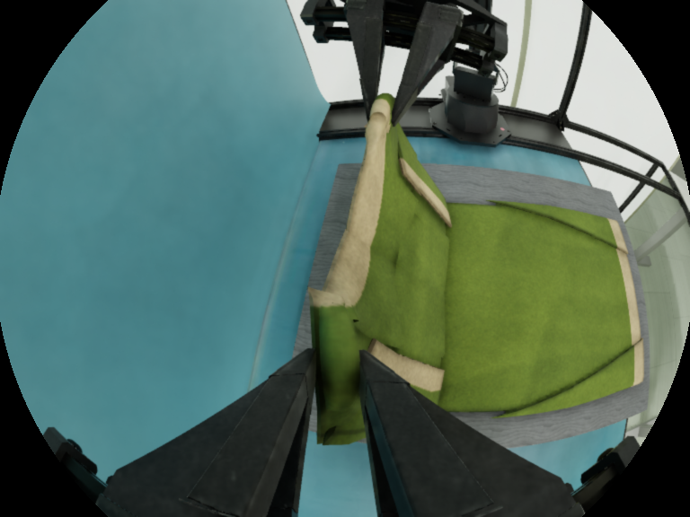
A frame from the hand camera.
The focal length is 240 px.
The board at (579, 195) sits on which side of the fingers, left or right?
right

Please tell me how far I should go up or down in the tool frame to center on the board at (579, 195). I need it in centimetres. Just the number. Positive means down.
-6.9

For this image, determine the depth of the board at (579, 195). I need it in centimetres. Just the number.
24.2

